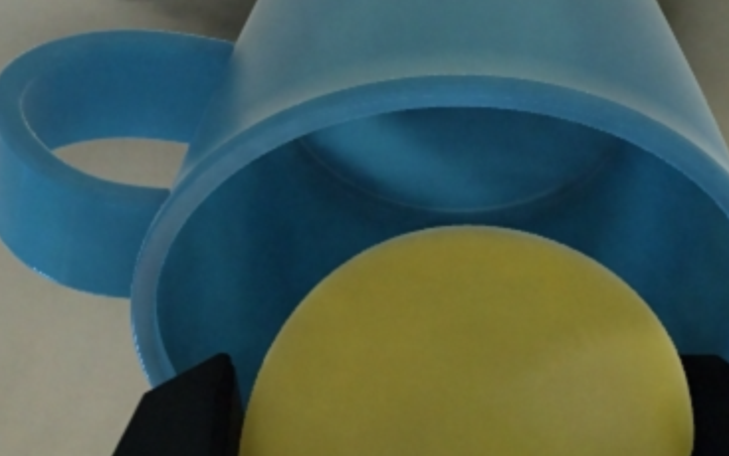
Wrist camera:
- measured depth of the point at (264, 437): 9.9 centimetres
- the yellow potato @ (502, 371) depth (from camera): 8.9 centimetres
- camera-to-point at (722, 16) distance: 14.5 centimetres
- the point at (527, 427) depth (from camera): 8.9 centimetres
- the point at (575, 173) camera distance: 15.8 centimetres
- lens-to-point at (599, 411) distance: 9.1 centimetres
